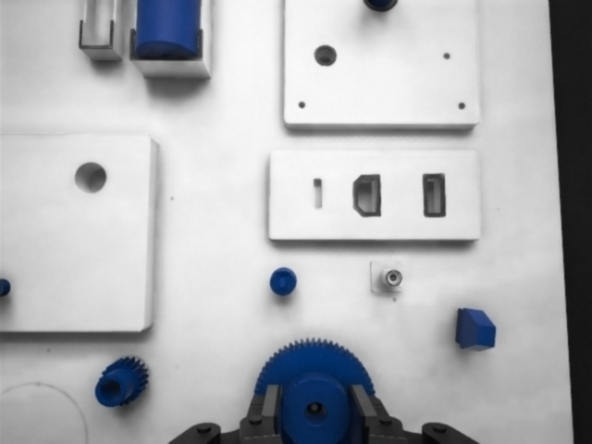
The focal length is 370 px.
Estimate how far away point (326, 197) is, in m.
0.205
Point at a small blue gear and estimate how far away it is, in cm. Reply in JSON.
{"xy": [129, 376], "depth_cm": 19.2}
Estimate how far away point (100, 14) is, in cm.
22.2
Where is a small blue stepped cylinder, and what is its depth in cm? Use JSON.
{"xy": [285, 287], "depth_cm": 19.6}
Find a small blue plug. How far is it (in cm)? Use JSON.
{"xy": [468, 328], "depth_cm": 19.1}
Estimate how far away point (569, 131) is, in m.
0.224
